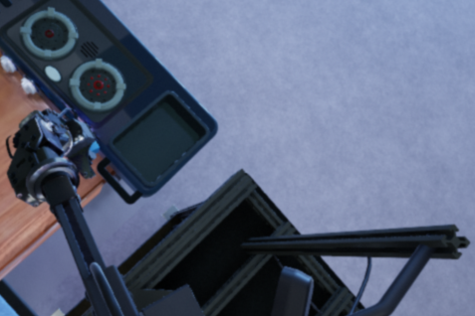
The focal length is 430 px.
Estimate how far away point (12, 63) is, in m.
0.667
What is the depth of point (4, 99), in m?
0.681
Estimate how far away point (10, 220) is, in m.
0.642
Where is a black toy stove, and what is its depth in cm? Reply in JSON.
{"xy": [135, 82], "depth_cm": 69.5}
